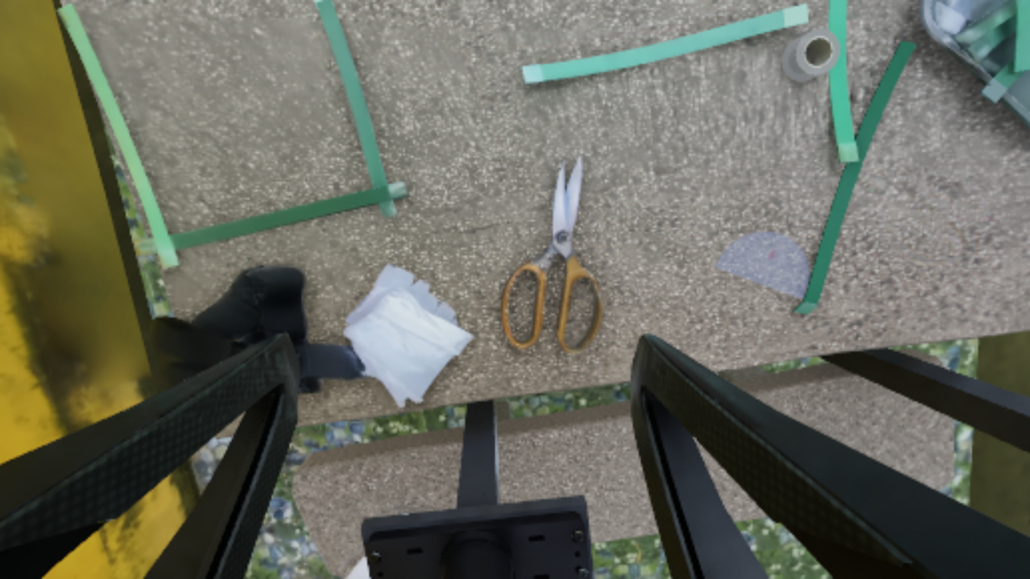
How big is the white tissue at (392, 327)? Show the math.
True size ≈ 11.4 cm
Edge pixels: (360, 301), (442, 368)
Apparent size = √((442 - 360)² + (368 - 301)²) = 106 px
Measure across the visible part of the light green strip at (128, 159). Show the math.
True size ≈ 27.1 cm
Edge pixels: (66, 4), (172, 267)
Apparent size = √((172 - 66)² + (267 - 4)²) = 284 px
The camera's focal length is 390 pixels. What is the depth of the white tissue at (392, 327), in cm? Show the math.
Depth = focal length × true size / apparent size = 390 × 11.4 / 106 = 41.9 cm
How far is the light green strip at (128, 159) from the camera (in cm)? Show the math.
Depth = focal length × true size / apparent size = 390 × 27.1 / 284 = 37.2 cm
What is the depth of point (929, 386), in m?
0.520
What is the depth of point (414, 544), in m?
0.354
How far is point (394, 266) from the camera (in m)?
0.416
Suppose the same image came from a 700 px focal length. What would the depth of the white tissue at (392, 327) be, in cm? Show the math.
Depth = focal length × true size / apparent size = 700 × 11.4 / 106 = 75.3 cm
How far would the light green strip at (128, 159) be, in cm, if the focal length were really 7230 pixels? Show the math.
Depth = focal length × true size / apparent size = 7230 × 27.1 / 284 = 689.9 cm
